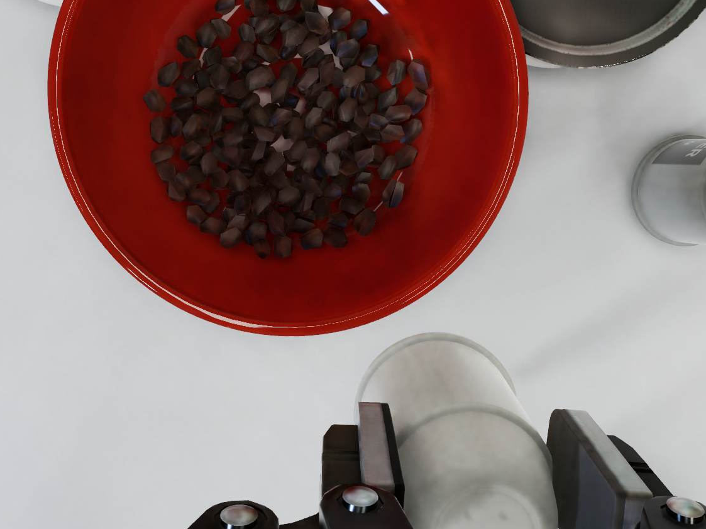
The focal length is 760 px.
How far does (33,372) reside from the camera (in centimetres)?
32.0

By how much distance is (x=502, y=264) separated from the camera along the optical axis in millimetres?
320

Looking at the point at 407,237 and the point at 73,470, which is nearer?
the point at 407,237

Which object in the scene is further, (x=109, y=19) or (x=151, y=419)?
(x=151, y=419)

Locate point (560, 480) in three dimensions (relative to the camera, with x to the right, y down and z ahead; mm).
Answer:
(42, 43, 155)

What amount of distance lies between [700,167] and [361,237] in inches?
4.92

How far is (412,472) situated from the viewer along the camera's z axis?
148 millimetres

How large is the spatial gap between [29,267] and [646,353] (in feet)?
0.862

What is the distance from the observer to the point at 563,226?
31.9 cm

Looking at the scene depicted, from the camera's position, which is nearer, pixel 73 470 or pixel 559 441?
pixel 559 441

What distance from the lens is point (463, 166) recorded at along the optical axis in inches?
11.10

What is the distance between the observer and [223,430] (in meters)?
0.325

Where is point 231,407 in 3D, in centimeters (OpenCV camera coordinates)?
(-5.2, 6.1, 32.4)

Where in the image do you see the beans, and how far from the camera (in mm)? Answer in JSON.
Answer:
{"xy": [187, 123], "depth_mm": 293}

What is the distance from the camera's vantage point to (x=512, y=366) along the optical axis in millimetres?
326

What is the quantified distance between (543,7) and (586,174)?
7.7 centimetres

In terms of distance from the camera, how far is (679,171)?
28.3 centimetres
